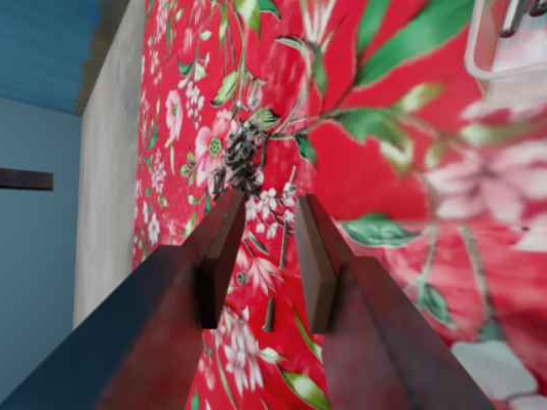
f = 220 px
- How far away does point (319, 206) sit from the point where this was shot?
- The camera is separated from point (319, 206) by 71 mm.
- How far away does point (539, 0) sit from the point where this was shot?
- The camera is separated from point (539, 0) by 68 mm.
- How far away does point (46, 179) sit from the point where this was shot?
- The camera is separated from point (46, 179) by 236 mm.
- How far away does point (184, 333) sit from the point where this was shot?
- The camera is separated from point (184, 333) by 35 mm.
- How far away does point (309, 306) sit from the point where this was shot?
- The camera is separated from point (309, 306) by 48 mm.
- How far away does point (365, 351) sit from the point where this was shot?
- The camera is separated from point (365, 351) by 27 mm.
